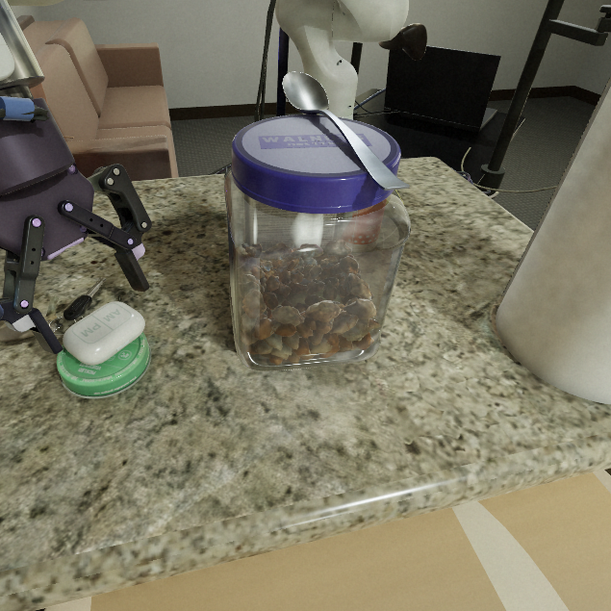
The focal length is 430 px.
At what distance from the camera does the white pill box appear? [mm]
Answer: The white pill box appears at a camera distance of 343 mm.
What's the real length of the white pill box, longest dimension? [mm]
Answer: The maximum extent of the white pill box is roughly 58 mm.
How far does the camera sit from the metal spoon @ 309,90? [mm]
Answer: Looking through the camera, the metal spoon @ 309,90 is about 349 mm away.
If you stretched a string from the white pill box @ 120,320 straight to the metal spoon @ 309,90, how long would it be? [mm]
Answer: The estimated distance from the metal spoon @ 309,90 to the white pill box @ 120,320 is 241 mm.
